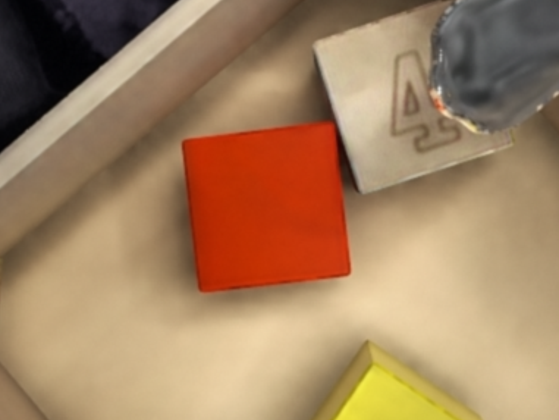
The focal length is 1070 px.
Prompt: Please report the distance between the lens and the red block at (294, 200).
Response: around 19.6 cm

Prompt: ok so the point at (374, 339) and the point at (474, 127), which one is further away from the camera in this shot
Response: the point at (374, 339)

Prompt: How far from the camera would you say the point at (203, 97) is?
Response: around 22.5 cm

